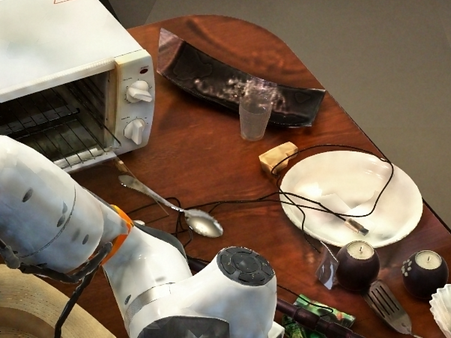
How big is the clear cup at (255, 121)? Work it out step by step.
Real size ≈ 7.4 cm
Edge pixels: (255, 94), (255, 140)
Apparent size = 140 - 94 = 46 px
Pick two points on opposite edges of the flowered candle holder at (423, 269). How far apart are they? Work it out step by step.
Real size ≈ 7.1 cm
Edge pixels: (406, 289), (443, 257)
Apparent size = √((443 - 406)² + (289 - 257)²) = 49 px
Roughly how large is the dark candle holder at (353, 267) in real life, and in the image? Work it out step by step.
Real size ≈ 7.3 cm
Edge pixels: (355, 290), (359, 240)
Apparent size = √((359 - 355)² + (290 - 240)²) = 50 px
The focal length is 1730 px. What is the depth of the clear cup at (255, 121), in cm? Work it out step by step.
Distance = focal length · real size / apparent size = 1730 · 7.4 / 46 = 278.3 cm
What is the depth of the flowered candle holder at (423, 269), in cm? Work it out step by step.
Distance = focal length · real size / apparent size = 1730 · 7.1 / 49 = 250.7 cm
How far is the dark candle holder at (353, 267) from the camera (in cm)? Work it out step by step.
Distance = focal length · real size / apparent size = 1730 · 7.3 / 50 = 252.6 cm
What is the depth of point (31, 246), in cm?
181.8
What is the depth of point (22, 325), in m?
2.313
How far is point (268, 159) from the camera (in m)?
2.728
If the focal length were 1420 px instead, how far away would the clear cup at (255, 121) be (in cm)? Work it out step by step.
Distance = focal length · real size / apparent size = 1420 · 7.4 / 46 = 228.4 cm
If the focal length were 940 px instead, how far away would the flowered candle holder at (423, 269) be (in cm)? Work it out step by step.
Distance = focal length · real size / apparent size = 940 · 7.1 / 49 = 136.2 cm
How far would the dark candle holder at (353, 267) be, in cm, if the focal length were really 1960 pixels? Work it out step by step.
Distance = focal length · real size / apparent size = 1960 · 7.3 / 50 = 286.2 cm
